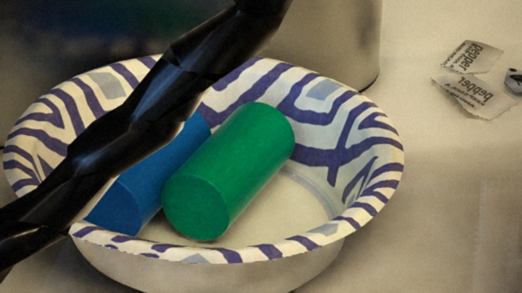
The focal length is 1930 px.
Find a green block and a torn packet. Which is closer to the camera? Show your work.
Green block: pixel (254, 129), depth ≈ 75.1 cm
Torn packet: pixel (466, 87), depth ≈ 83.8 cm
Compare the depths: 75.1 < 83.8
Closer: green block
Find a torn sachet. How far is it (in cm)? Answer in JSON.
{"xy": [460, 61], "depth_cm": 85.6}
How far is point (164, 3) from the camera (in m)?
0.779
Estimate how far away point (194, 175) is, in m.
0.721
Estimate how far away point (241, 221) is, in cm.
74.9
